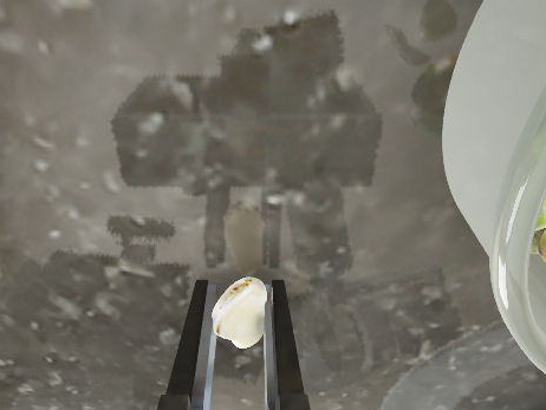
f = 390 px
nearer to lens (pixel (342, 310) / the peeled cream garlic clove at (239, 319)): The peeled cream garlic clove at (239, 319)
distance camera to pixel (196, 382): 10 cm
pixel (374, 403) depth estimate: 19 cm
